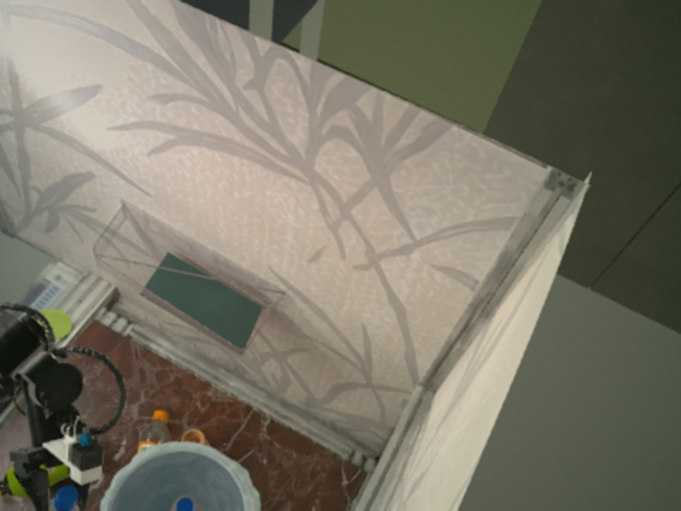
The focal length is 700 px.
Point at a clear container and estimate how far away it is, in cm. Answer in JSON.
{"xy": [138, 256], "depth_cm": 130.5}
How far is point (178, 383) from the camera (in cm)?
152.3
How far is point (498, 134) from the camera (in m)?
2.291
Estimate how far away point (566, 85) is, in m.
2.034
